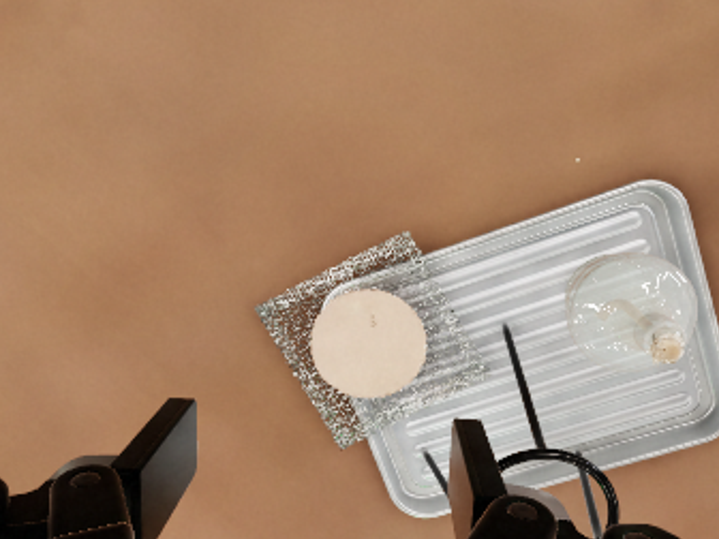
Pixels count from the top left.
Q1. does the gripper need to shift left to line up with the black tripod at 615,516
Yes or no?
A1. no

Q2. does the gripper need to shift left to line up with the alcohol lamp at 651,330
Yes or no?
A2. no

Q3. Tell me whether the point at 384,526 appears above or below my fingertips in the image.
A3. below

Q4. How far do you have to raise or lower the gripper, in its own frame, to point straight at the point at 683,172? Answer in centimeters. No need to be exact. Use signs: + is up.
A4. 6

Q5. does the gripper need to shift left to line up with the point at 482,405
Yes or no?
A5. no

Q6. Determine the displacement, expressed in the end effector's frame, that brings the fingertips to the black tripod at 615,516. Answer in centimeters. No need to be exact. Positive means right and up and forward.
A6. 14, -12, 14

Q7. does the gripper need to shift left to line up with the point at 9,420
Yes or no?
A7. yes

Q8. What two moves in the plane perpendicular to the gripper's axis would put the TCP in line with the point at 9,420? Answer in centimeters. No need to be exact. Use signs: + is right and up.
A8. -29, -14

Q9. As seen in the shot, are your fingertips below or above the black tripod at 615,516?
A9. above

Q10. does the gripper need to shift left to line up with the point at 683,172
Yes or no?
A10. no

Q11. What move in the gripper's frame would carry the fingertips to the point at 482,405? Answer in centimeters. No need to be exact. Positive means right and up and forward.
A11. 9, -11, 27

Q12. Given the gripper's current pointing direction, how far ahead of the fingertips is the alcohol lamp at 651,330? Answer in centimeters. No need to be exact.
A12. 18

